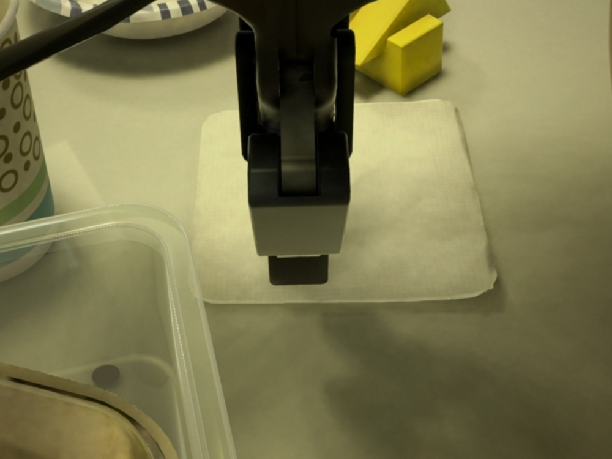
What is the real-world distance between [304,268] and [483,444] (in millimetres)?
89

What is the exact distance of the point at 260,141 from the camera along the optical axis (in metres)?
0.24

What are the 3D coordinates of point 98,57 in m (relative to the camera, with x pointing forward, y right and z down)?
(0.492, -0.113, -0.094)

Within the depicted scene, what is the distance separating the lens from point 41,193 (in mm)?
376

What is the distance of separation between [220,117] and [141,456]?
0.801 ft

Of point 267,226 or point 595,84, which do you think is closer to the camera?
point 267,226

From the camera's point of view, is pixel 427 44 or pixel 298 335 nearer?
pixel 298 335

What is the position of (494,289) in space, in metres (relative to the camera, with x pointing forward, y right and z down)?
(0.368, 0.077, 0.025)

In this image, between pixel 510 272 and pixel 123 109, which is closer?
pixel 510 272

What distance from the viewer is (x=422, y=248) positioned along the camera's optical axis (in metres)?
0.38

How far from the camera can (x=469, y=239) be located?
0.38 meters

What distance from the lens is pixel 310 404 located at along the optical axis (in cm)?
33.6

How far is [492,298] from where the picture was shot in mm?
365

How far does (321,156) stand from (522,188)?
19.3 cm

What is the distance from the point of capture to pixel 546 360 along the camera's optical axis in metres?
0.34

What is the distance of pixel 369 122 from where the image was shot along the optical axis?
441mm

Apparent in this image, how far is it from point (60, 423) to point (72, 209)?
207mm
